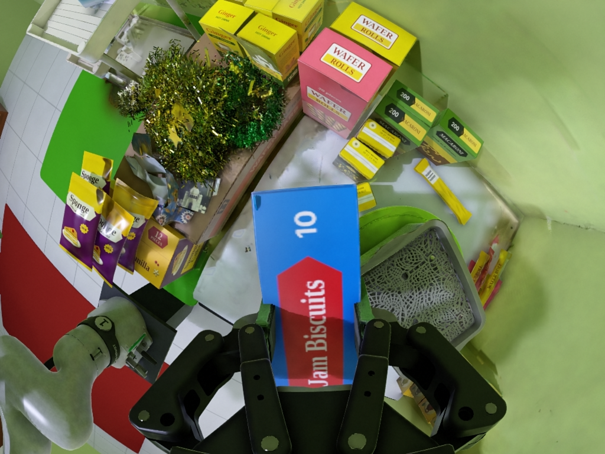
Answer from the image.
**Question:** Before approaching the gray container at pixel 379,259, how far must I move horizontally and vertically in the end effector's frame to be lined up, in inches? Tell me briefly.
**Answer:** Move 3.8 inches right and 3.2 inches down.

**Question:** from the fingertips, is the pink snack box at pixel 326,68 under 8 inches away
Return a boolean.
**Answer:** False

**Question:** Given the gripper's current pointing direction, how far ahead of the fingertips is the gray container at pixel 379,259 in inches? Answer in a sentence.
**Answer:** Only counting the approach direction, the gray container is forward of the fingertip plane by 7.3 inches.

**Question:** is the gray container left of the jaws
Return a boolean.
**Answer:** False

